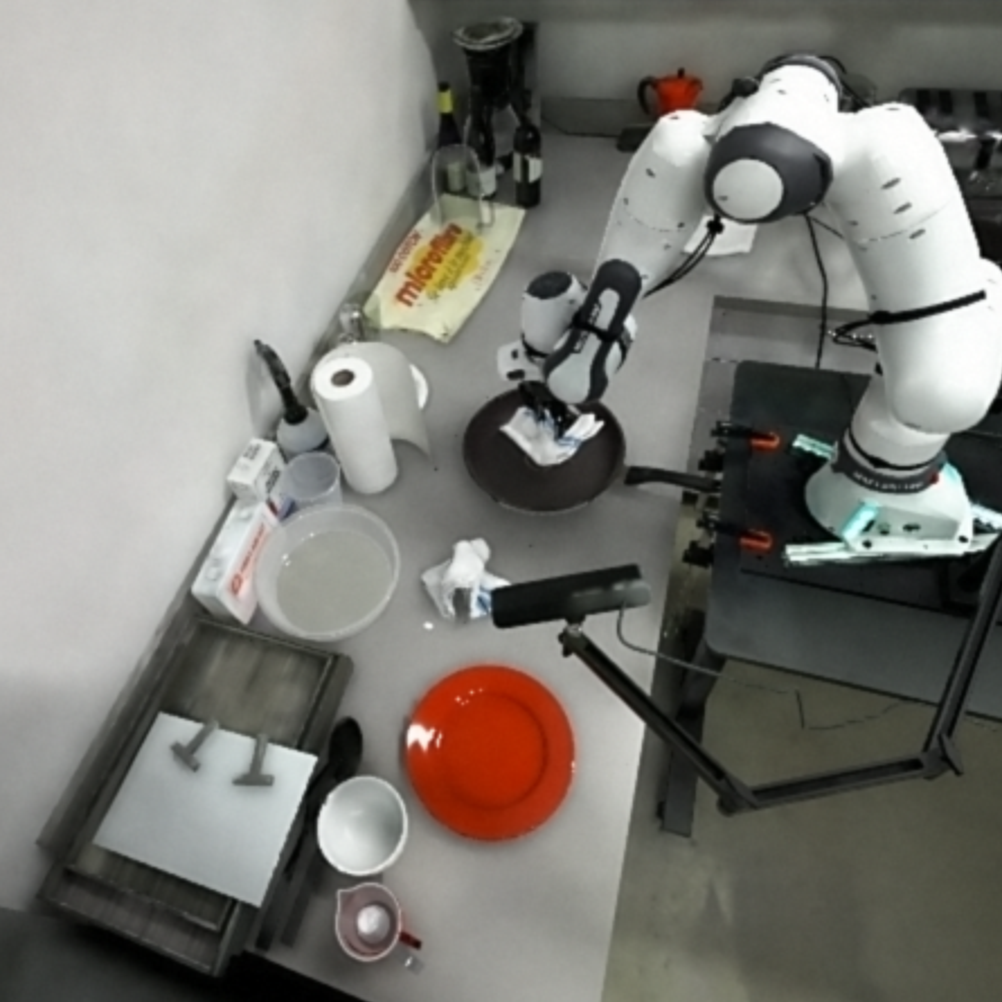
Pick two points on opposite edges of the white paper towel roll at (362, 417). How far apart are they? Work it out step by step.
Physical size ≈ 19.0 cm
Endpoints: (326, 432), (417, 396)
Size in the image = √((417 − 326)² + (432 − 396)²) = 98 px
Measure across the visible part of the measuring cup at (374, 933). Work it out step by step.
Physical size ≈ 8.2 cm
Endpoints: (342, 947), (400, 922)
Size in the image = √((400 − 342)² + (947 − 922)²) = 63 px
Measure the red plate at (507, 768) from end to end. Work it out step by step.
Physical size ≈ 25.8 cm
Endpoints: (489, 664), (489, 839)
Size in the image = 839 − 664 = 175 px
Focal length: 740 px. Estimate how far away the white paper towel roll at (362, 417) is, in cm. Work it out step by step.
Distance from the camera = focal length × physical size / size in the image = 740 × 19.0 / 98 = 143.5 cm
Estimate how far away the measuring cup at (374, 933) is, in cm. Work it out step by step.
Distance from the camera = focal length × physical size / size in the image = 740 × 8.2 / 63 = 96.3 cm
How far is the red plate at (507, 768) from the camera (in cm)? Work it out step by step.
Distance from the camera = focal length × physical size / size in the image = 740 × 25.8 / 175 = 109.1 cm
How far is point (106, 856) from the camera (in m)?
1.10
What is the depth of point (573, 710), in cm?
118.8
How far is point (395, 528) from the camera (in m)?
1.44
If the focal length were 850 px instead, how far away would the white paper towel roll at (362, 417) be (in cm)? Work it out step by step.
Distance from the camera = focal length × physical size / size in the image = 850 × 19.0 / 98 = 164.8 cm
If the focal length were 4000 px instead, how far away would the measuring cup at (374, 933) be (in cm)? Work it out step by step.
Distance from the camera = focal length × physical size / size in the image = 4000 × 8.2 / 63 = 520.6 cm
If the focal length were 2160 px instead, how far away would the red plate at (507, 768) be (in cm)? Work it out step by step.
Distance from the camera = focal length × physical size / size in the image = 2160 × 25.8 / 175 = 318.4 cm
